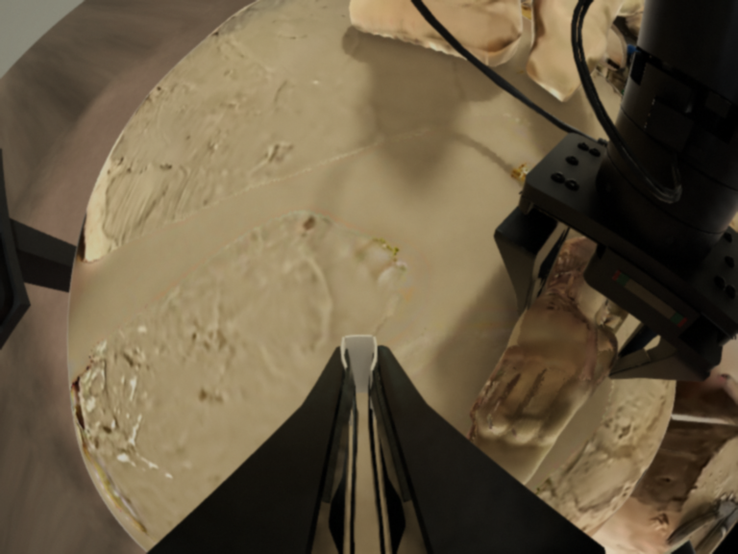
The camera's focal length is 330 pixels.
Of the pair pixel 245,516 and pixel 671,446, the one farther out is pixel 671,446.
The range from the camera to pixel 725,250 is 79mm.
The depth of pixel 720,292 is 69mm.
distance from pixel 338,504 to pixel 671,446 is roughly 632mm
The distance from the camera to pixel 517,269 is 140mm.
